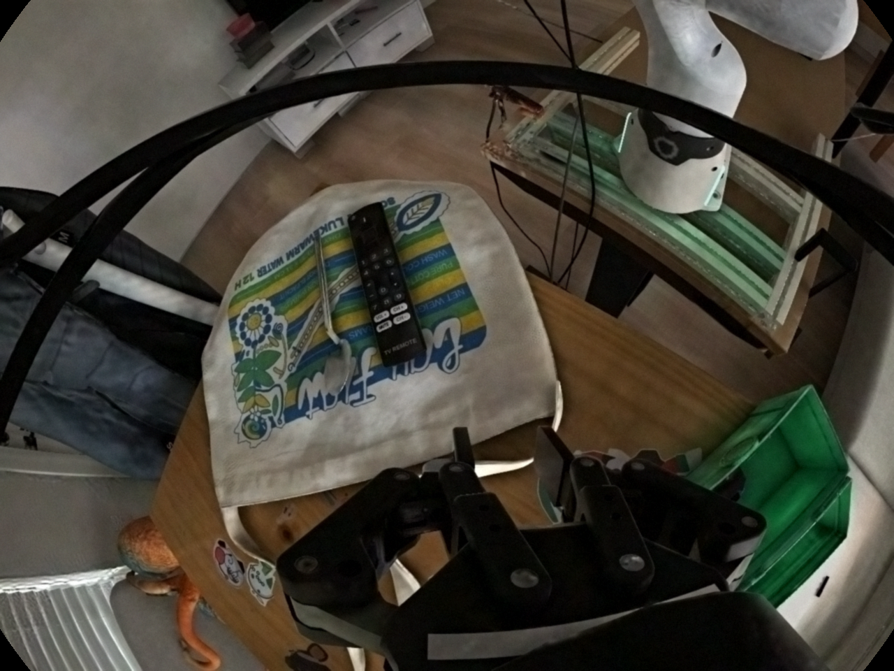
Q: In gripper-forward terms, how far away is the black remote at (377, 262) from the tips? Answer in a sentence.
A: In the gripper's forward direction, the gap from the tips to the black remote measures 6.0 in.
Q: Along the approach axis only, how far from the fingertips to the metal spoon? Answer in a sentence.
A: Along where the gripper points, the separation between its tips and the metal spoon is 5.3 in.
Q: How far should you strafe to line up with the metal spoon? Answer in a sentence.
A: The sideways correction needed to align the end effector with the metal spoon is 4.3 in left.
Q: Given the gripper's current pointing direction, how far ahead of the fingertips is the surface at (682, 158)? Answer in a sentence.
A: The surface at (682, 158) lies ahead of the gripper tips, along the gripper axis, by 7.9 in.
